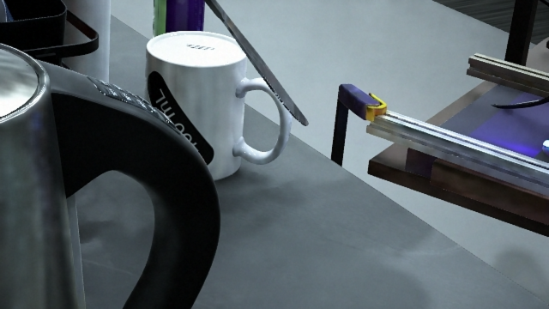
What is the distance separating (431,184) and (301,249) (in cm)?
39.7

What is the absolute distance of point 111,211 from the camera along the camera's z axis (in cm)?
82.1

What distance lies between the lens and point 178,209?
507mm

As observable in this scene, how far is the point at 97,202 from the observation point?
2.727 feet

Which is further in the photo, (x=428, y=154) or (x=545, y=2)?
(x=545, y=2)

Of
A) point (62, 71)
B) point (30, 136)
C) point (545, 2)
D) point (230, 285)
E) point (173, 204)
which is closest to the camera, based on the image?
point (30, 136)

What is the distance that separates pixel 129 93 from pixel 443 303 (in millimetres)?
340

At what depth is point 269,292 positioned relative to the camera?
0.735 metres

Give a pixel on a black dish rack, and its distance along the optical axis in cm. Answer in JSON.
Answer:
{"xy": [90, 45], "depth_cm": 80.2}

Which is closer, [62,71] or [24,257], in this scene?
[24,257]

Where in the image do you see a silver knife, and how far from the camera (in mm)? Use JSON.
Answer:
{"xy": [272, 80], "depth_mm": 691}

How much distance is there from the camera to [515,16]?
56.55 inches

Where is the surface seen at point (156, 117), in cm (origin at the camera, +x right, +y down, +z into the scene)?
(-5.5, -1.7, 48.4)

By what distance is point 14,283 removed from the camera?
1.404ft

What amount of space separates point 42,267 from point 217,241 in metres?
0.111

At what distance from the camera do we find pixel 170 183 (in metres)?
0.497

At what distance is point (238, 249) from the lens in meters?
0.784

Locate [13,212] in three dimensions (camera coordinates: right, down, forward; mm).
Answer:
(-105, 23, 419)

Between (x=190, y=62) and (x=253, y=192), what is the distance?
4.76 inches
